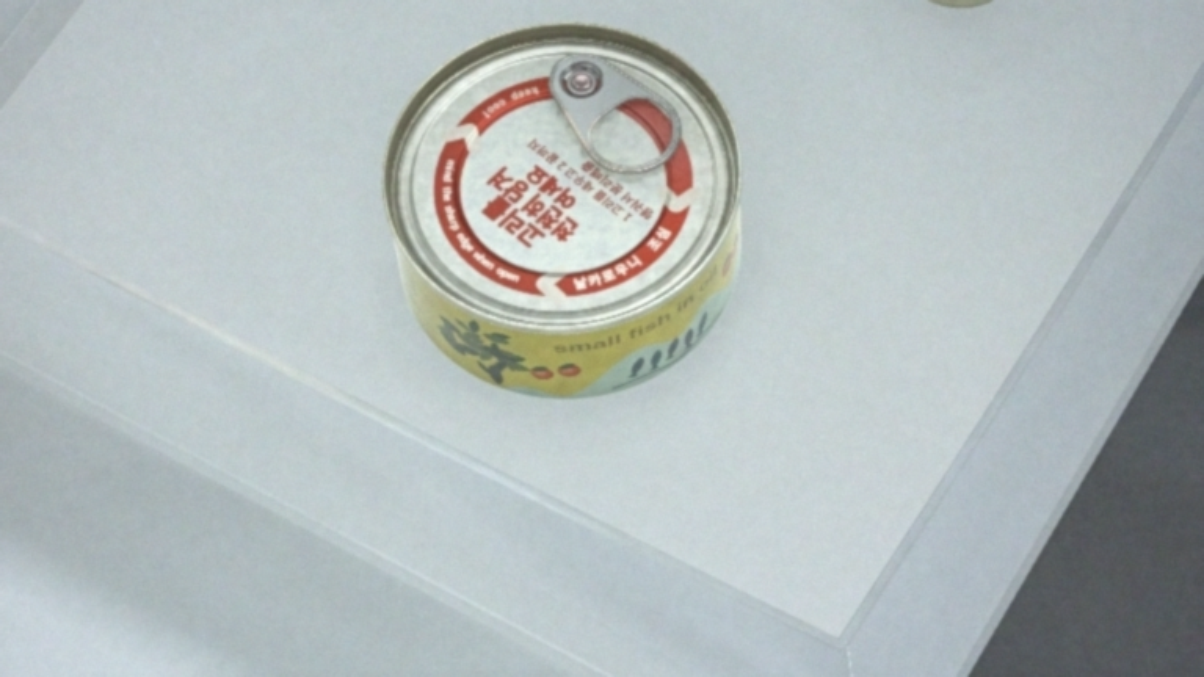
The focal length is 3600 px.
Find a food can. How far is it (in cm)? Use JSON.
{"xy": [571, 218], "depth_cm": 75.3}
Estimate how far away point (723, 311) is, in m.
0.771
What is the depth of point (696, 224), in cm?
75.0
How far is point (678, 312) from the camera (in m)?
0.748
